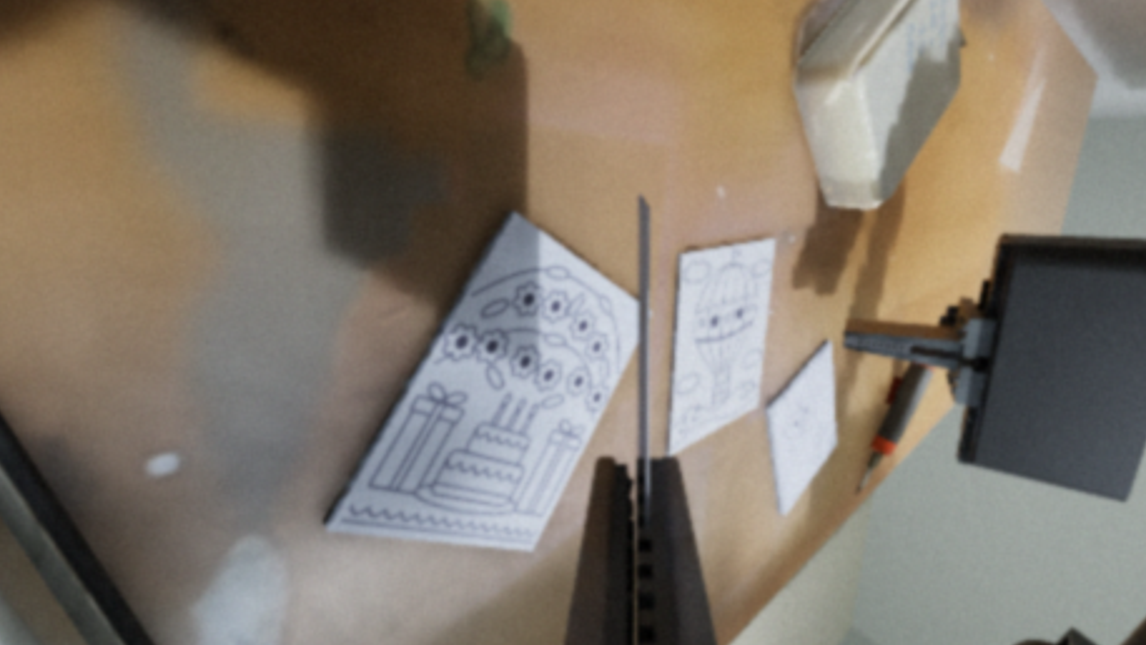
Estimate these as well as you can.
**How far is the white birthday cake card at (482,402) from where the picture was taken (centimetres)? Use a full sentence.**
The white birthday cake card at (482,402) sits 19.1 cm from the camera.

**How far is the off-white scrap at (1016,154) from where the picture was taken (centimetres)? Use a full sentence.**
The off-white scrap at (1016,154) sits 76.5 cm from the camera.

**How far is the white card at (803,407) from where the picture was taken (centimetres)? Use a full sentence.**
The white card at (803,407) sits 39.6 cm from the camera.

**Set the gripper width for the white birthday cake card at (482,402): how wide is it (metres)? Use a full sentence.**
The width across the white birthday cake card at (482,402) works out to 0.122 m.

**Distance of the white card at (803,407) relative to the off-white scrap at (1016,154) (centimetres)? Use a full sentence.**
As the crow flies, the off-white scrap at (1016,154) to the white card at (803,407) is 65.4 cm.

